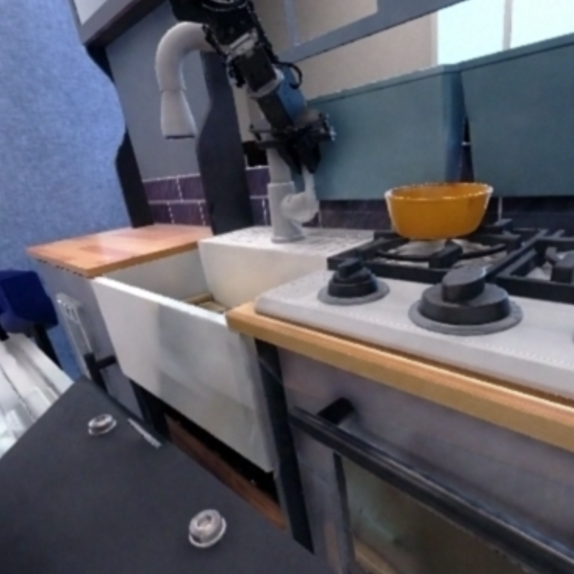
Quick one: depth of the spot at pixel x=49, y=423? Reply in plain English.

About 5.4 inches from the camera.

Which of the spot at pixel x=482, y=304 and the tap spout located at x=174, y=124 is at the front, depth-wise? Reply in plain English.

That's the spot at pixel x=482, y=304.

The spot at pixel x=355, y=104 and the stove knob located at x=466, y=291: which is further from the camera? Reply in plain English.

the spot at pixel x=355, y=104

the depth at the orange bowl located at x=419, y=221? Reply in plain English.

Estimated at 11.4 inches.

